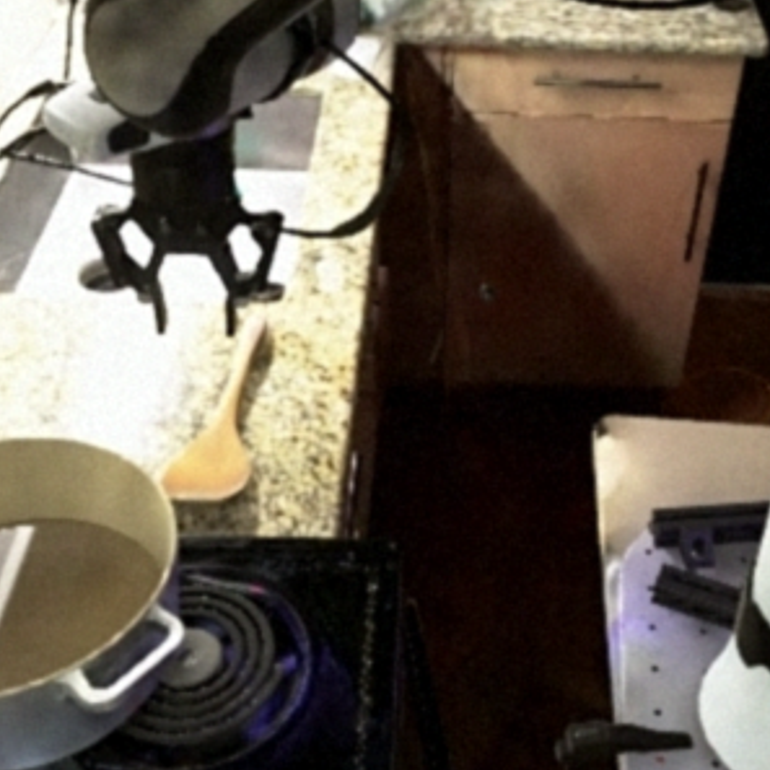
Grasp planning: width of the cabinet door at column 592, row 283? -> about 1.5 feet
